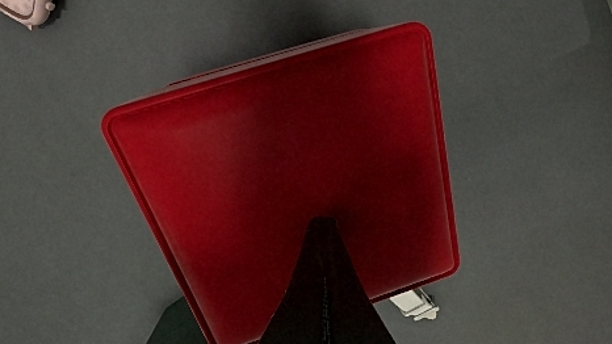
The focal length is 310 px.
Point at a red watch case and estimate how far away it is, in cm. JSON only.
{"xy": [377, 97], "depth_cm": 9.3}
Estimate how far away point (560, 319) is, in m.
0.225
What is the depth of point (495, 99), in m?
0.174
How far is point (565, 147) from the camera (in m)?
0.181
